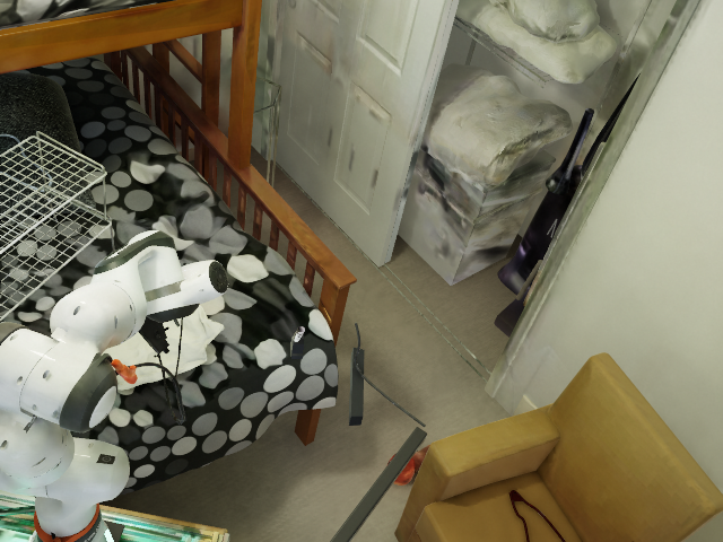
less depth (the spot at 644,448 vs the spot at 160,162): the spot at 644,448
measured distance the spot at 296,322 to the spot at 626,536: 1.11 m
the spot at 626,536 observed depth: 2.00 m
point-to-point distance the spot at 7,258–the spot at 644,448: 1.86 m
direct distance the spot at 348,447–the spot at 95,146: 1.42 m
